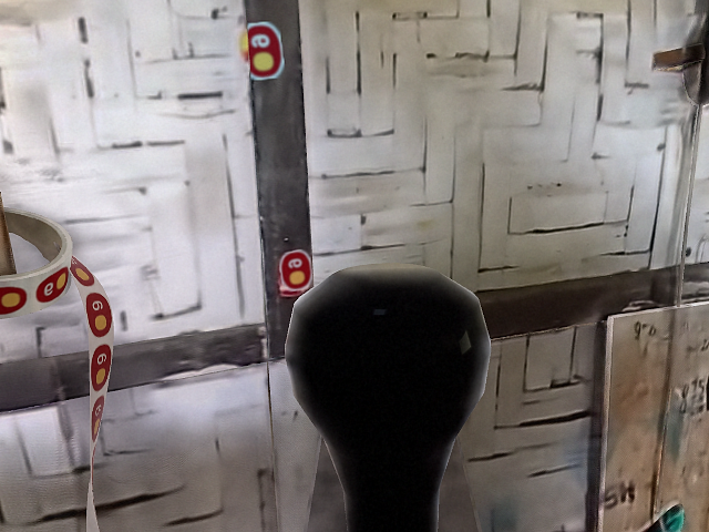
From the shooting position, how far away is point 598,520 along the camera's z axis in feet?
2.527

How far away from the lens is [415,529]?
117 millimetres

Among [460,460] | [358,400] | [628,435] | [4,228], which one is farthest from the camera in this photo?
[628,435]

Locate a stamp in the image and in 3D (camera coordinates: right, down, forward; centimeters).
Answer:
(379, 371), at (0.4, 1.6, 10.0)

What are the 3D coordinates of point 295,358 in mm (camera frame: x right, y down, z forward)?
(-10, 15, 108)

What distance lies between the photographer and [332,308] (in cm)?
10.6

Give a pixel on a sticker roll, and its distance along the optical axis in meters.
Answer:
[38, 290], 0.458 meters

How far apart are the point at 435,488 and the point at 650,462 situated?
748mm

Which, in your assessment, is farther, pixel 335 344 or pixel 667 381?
pixel 667 381

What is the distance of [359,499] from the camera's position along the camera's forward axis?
116 millimetres

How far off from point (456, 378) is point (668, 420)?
756mm

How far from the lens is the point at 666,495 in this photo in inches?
31.08

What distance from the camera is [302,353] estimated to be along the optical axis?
107mm

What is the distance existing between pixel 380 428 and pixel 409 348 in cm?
1.3

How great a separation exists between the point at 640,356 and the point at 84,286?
0.559 meters

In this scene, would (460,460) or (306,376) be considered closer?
(306,376)

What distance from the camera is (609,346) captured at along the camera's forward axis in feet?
2.317

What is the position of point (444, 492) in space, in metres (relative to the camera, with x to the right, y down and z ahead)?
(0.021, 0.053, 0.158)

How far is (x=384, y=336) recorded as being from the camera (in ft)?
0.328
